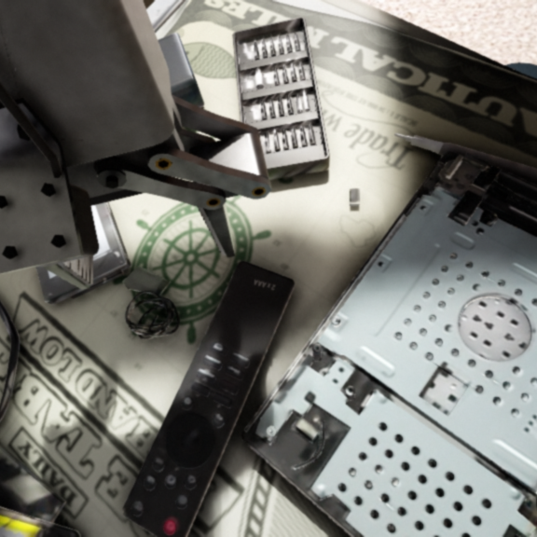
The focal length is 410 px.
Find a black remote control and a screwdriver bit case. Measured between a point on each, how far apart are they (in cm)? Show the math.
Black remote control: pixel (205, 397), depth ≈ 25.7 cm
Screwdriver bit case: pixel (281, 140), depth ≈ 32.0 cm
Gap in the image plane ≈ 19.0 cm
Depth gap = 32.0 - 25.7 = 6.3 cm
Straight-line distance = sqrt(gap in the image plane^2 + depth gap^2) = sqrt(19.0^2 + 6.3^2) = 20.0 cm
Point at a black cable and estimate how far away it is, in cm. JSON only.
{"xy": [14, 350], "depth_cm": 30.5}
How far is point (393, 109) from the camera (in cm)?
32.1
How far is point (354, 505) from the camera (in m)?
0.225
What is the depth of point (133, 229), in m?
0.328
